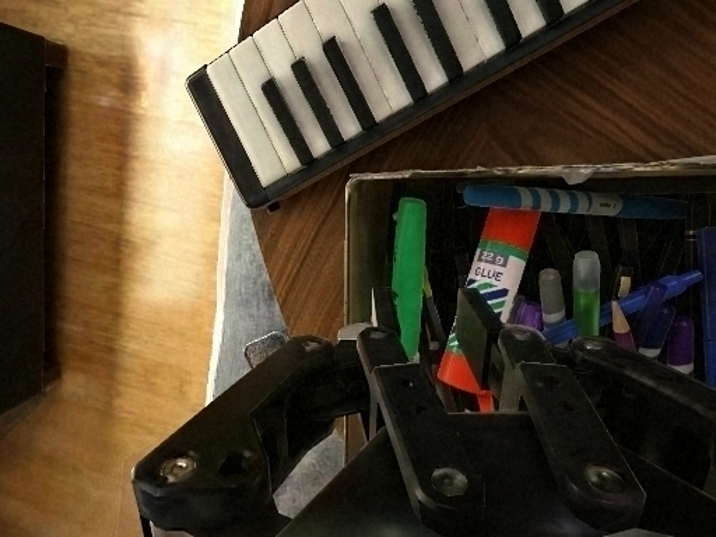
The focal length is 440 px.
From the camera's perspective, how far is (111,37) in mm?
1346

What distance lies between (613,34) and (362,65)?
0.488 ft

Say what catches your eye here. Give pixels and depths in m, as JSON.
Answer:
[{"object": "marker", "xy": [529, 202], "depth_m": 0.213}]

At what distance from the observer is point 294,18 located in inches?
10.19

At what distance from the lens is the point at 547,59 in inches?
10.52

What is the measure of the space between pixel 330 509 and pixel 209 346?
152.8 centimetres

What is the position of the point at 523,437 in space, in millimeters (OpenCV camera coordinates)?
(33, 34, 88)

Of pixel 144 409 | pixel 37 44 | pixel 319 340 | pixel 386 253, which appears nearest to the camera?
pixel 319 340

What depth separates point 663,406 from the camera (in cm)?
10.2

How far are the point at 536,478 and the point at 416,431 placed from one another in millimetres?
22

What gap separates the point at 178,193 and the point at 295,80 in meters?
1.267

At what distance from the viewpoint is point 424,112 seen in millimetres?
252

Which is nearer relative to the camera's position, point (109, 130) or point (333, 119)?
point (333, 119)

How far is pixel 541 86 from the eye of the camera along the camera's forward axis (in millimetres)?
271

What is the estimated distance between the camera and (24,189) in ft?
4.445

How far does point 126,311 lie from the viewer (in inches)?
60.65

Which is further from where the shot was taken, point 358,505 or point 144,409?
point 144,409

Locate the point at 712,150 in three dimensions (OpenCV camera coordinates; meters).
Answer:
(0.208, -0.069, 0.256)
